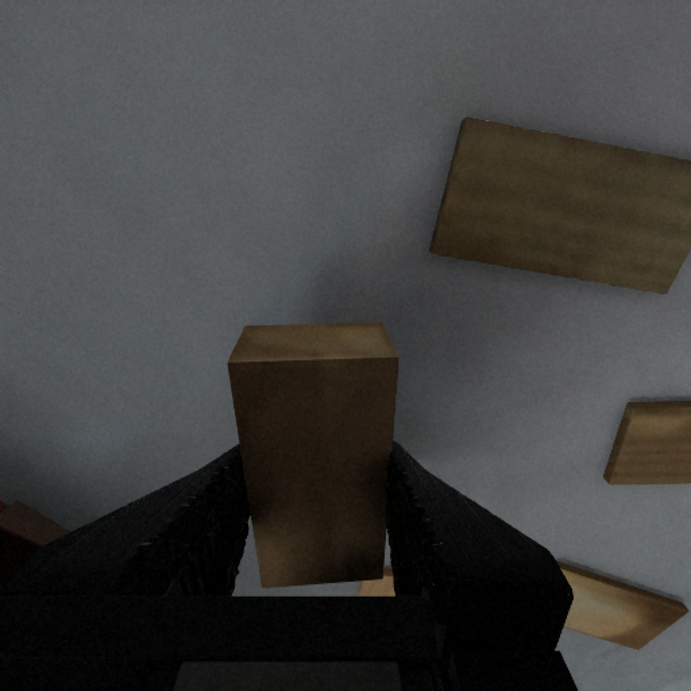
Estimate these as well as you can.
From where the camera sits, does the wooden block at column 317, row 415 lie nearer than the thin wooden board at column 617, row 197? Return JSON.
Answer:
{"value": true}
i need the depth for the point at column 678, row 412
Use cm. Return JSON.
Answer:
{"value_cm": 16.8}
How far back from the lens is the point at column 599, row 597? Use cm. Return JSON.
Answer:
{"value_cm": 22.3}
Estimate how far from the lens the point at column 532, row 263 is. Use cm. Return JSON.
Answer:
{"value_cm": 14.2}
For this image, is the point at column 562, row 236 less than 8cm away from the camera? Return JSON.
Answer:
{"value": false}
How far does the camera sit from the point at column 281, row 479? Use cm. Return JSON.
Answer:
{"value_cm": 11.7}
